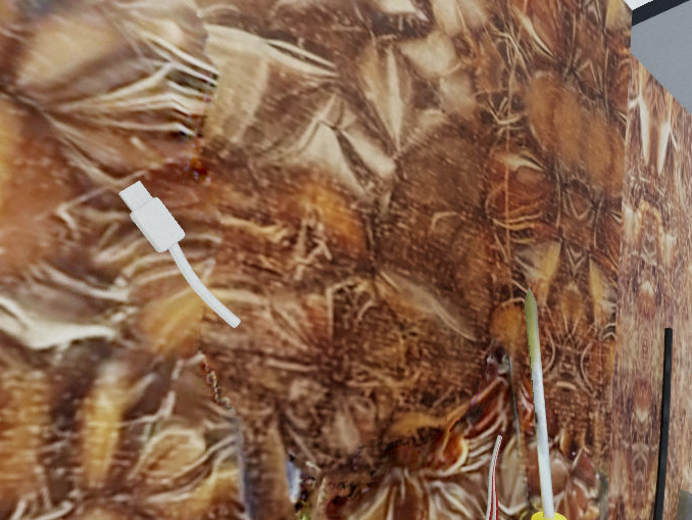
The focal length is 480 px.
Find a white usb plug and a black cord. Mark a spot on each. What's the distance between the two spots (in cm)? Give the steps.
White usb plug: at (160, 237), depth ≈ 13.5 cm
Black cord: at (660, 468), depth ≈ 33.3 cm
Gap across the image ≈ 31.6 cm
Depth gap = 33.3 - 13.5 = 19.8 cm
Distance = √(gap across the image² + depth gap²) = √(31.6² + 19.8²) = 37.3 cm
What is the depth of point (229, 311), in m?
0.147
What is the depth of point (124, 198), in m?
0.132
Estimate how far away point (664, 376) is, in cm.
35.3
